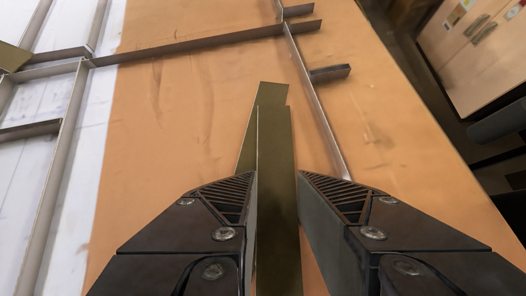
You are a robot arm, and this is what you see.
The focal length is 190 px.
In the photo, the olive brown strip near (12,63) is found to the left of the gripper.
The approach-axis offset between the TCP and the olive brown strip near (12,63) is 0.064 m.
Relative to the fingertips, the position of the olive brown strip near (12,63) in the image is higher.
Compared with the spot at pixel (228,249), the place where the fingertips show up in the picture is higher.
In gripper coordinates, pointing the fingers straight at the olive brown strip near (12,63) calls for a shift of 0.225 m to the left and 0.093 m up.
